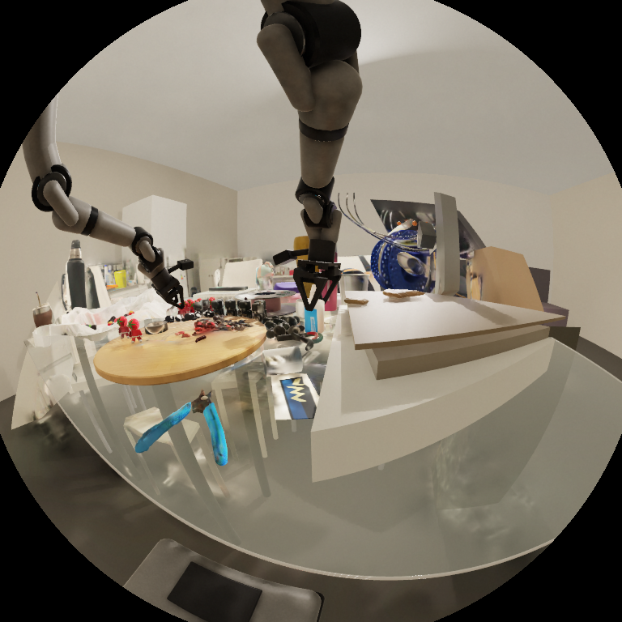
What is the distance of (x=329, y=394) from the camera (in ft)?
0.552

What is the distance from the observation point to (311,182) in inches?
13.09

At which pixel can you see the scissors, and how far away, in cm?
[291, 337], 45.7 cm

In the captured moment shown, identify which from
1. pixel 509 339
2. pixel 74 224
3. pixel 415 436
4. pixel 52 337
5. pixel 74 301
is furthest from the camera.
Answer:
pixel 74 301

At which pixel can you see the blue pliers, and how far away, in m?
(150, 436), 0.158 m

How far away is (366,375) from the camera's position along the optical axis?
0.645 feet

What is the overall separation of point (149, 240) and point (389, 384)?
0.588m

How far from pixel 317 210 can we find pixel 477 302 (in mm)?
339

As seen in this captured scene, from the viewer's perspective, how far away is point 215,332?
1.528 feet

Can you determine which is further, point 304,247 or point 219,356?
point 304,247

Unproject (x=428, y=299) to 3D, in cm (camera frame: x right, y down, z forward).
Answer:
(21.4, -2.1, 38.1)

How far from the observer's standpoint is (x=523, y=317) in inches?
8.88

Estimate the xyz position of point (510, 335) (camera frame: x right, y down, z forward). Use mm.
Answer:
(254, 31, 214)

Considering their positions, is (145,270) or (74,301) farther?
(74,301)

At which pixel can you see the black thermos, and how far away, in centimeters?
(79,298), 57.3 centimeters

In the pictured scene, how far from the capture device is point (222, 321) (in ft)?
1.755

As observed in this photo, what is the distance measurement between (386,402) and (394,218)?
67.9 centimetres

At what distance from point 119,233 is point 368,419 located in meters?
0.575

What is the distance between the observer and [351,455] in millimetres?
140

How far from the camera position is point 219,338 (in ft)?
1.389
